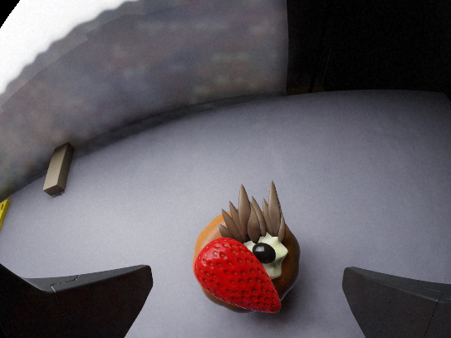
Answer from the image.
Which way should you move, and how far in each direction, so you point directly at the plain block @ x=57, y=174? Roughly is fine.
20cm left, 5cm up

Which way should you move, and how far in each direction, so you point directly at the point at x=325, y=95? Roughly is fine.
8cm right, 14cm up

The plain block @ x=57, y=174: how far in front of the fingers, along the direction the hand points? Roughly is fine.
Approx. 7cm

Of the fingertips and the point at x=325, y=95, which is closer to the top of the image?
The point at x=325, y=95

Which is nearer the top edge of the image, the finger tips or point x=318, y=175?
Point x=318, y=175

